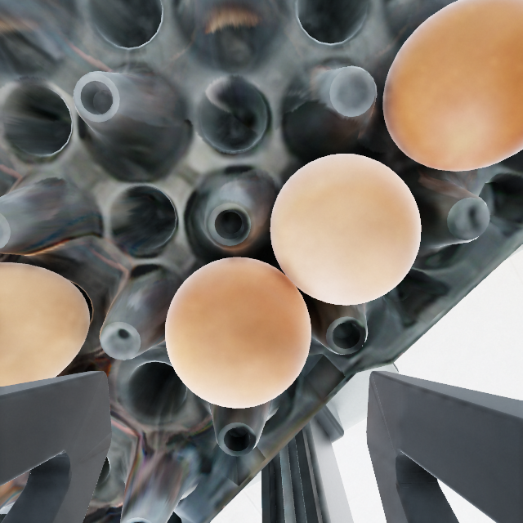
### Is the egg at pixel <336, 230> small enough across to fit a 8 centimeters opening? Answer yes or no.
Yes.

